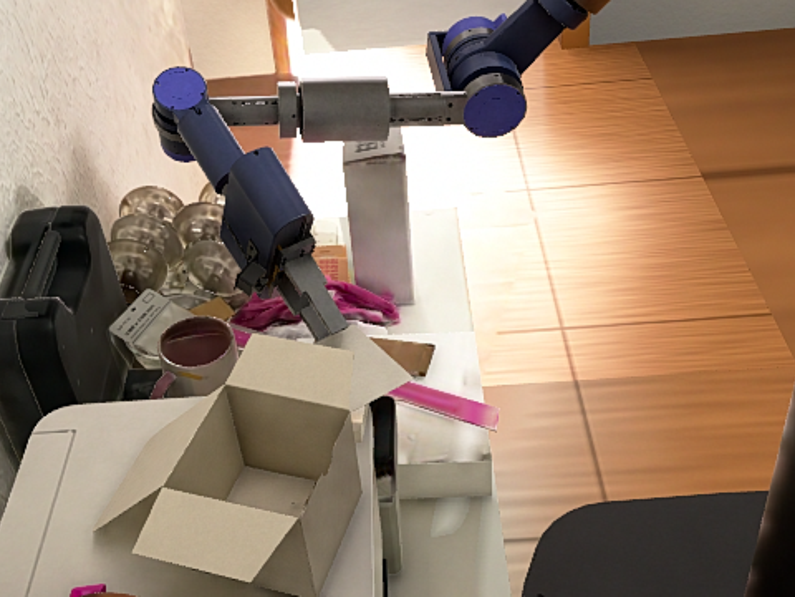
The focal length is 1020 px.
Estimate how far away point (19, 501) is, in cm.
87.9
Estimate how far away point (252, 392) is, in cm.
81.4
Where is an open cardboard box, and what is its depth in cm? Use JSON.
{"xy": [282, 408], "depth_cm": 81.3}
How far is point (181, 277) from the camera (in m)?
1.393
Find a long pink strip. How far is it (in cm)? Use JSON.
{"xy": [446, 403], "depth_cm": 108.2}
